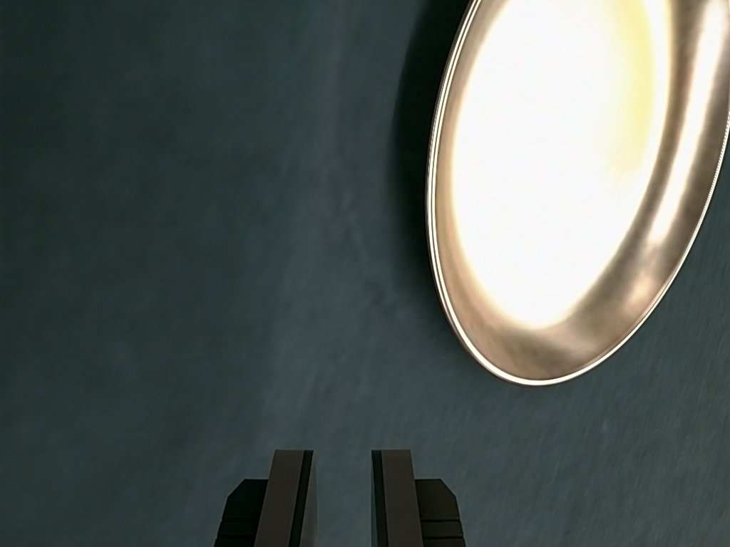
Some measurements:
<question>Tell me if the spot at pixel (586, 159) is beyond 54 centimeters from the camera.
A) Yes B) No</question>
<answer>B) No</answer>
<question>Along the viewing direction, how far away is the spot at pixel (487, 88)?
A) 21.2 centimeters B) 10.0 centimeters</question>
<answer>A) 21.2 centimeters</answer>
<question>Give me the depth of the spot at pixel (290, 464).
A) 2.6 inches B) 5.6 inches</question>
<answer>B) 5.6 inches</answer>
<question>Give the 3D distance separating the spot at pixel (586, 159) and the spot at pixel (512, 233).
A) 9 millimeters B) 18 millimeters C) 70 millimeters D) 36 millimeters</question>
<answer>D) 36 millimeters</answer>
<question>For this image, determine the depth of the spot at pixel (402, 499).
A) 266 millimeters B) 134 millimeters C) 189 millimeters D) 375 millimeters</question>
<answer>B) 134 millimeters</answer>
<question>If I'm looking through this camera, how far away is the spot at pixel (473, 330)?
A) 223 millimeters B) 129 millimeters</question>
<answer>A) 223 millimeters</answer>
